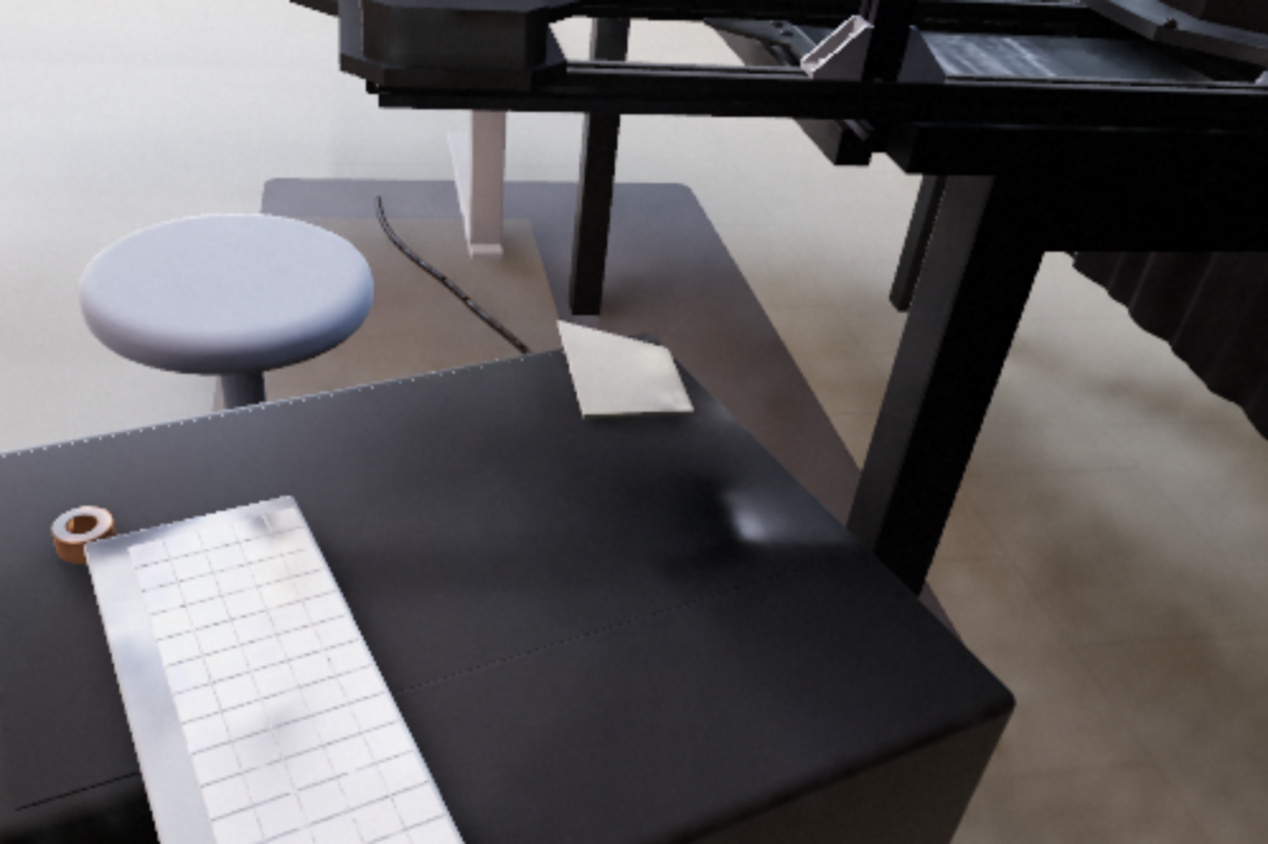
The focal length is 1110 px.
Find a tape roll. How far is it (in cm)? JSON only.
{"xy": [69, 542], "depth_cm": 61.0}
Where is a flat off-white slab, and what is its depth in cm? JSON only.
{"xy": [621, 367], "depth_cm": 82.8}
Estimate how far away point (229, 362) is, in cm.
89.7
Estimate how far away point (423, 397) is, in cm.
78.0
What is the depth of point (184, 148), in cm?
235.1
